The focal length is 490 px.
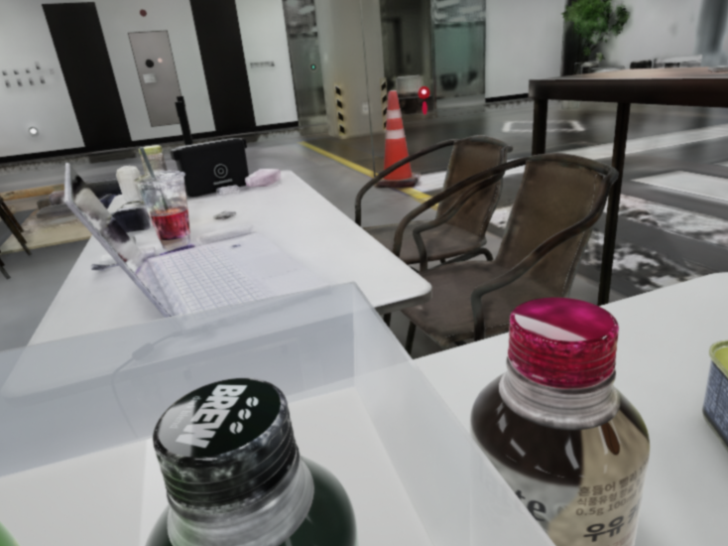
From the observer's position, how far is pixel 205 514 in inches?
4.99

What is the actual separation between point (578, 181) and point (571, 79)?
0.26 m

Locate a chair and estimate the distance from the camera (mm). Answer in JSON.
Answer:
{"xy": [565, 203], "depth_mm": 1355}

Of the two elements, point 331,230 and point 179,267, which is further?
point 331,230

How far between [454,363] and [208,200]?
4.087 ft

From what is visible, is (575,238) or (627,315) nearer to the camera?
(627,315)

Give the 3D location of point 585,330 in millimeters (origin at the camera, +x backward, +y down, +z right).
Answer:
(-164, 19, 75)

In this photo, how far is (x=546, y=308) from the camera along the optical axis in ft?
0.59

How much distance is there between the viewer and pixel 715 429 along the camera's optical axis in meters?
0.29

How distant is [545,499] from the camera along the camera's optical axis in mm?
167

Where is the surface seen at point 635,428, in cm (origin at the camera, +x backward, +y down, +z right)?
(-17.2, 5.5, 9.6)

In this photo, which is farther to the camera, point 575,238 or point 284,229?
point 575,238

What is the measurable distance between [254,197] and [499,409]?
4.460 feet

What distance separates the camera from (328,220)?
3.814 feet

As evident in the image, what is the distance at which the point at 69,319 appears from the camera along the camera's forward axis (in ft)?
2.57

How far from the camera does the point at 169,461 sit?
12.2 centimetres

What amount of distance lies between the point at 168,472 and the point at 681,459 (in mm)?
285

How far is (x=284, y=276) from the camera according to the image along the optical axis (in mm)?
832

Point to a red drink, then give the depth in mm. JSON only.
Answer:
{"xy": [158, 204], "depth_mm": 1008}
